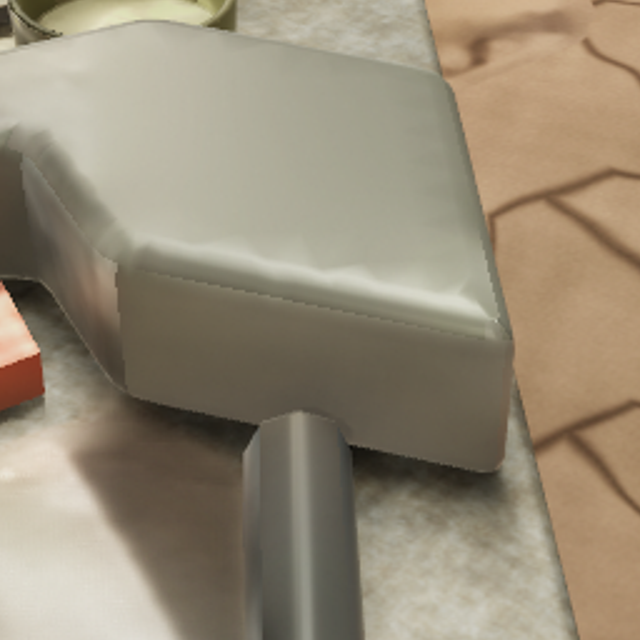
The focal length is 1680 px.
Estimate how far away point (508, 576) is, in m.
0.340
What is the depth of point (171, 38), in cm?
40.3
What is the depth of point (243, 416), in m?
0.359
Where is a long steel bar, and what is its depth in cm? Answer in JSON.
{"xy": [281, 536], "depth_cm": 31.4}
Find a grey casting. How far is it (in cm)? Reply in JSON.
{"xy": [126, 156], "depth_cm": 36.3}
